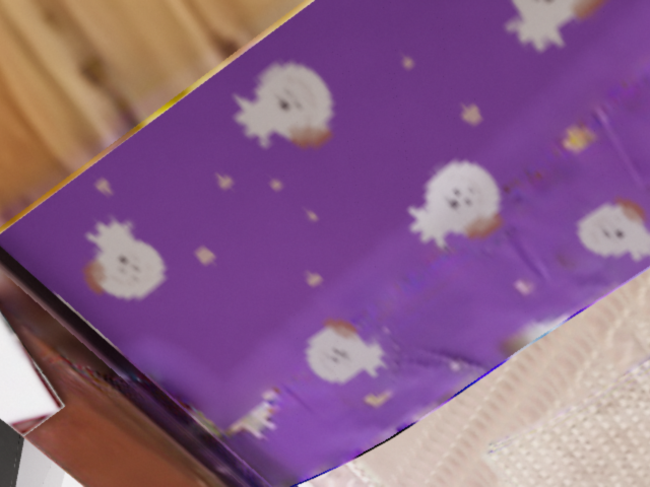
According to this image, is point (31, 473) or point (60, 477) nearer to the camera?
point (31, 473)

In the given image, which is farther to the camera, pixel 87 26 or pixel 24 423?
pixel 24 423

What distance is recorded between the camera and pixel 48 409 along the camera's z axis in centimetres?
51.9

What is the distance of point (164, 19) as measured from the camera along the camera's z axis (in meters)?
0.138

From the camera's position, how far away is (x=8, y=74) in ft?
0.465

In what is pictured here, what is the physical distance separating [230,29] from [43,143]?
3.6 centimetres

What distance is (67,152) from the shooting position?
5.80 inches

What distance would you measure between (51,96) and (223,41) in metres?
0.029

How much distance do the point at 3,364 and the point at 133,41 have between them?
408 mm

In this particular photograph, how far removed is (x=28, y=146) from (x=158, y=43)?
2.8cm

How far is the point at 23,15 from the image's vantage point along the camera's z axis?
5.43 inches

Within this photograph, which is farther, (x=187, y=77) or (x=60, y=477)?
(x=60, y=477)

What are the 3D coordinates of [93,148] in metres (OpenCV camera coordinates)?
(-0.037, -0.015, 0.147)

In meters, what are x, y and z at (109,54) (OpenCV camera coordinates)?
(-0.033, -0.029, 0.140)

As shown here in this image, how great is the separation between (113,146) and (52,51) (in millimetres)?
17

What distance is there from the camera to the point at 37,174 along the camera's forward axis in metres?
0.149

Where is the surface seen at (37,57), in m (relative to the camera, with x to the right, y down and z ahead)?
(-0.044, -0.029, 0.141)

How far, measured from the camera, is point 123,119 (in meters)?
0.145

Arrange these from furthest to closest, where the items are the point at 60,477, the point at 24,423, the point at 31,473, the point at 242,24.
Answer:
the point at 60,477 → the point at 31,473 → the point at 24,423 → the point at 242,24

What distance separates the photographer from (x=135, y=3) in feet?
0.450

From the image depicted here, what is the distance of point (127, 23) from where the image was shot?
0.454ft

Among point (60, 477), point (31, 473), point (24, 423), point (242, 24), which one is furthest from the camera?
point (60, 477)
